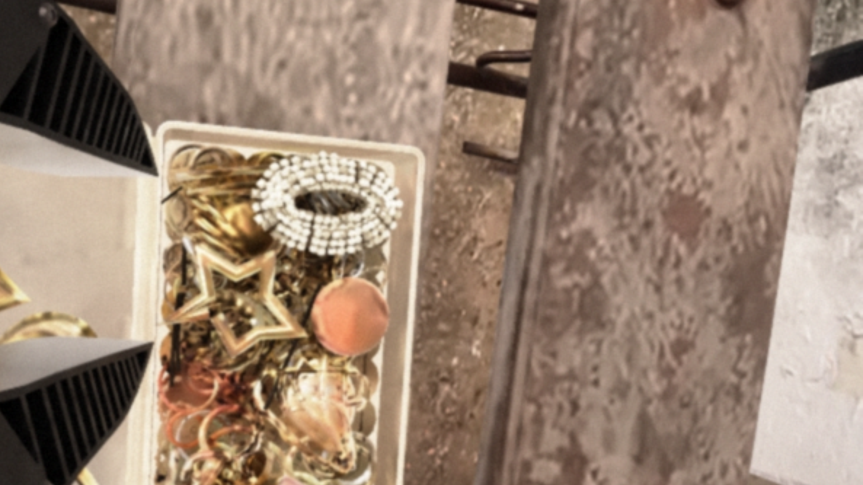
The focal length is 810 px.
Straight-line distance, gripper fingertips to the silver rhinestone bracelet? Report lengths in meters. -> 0.069m
What is the lateral distance, with direction, from the gripper tips to the gold star charm at (268, 258)? Report lengths in meters. -> 0.022m right
tcp to the shell earring at (325, 396) along the approach axis, how far
Report lengths in meters. -> 0.057m
how do i move the hand so it points straight at the shell earring at (325, 396), left/right and up/down
Report lengths in meters. -> 0.036m right / 0.040m down
Looking down from my wrist, is the surface at (725, 200) off to my left? Write 1 for yes and 0 for no. -> 0
